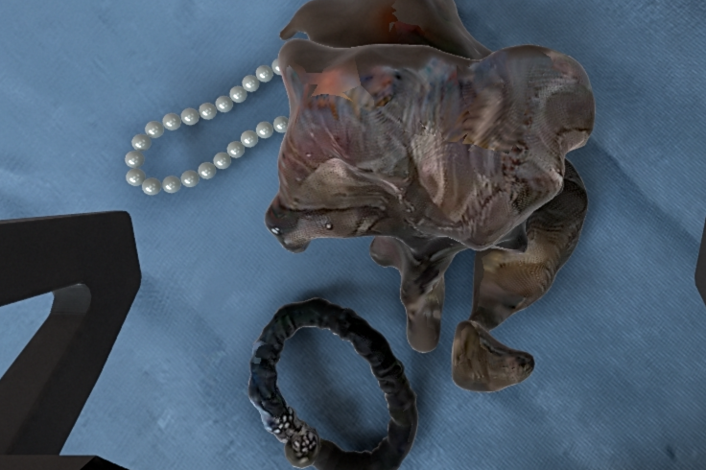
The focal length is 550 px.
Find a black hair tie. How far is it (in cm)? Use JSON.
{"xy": [347, 323], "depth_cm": 17.2}
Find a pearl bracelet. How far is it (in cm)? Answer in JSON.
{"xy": [171, 184], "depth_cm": 17.7}
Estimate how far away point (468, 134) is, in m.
0.126
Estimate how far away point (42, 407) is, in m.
0.072
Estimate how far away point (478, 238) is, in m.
0.127
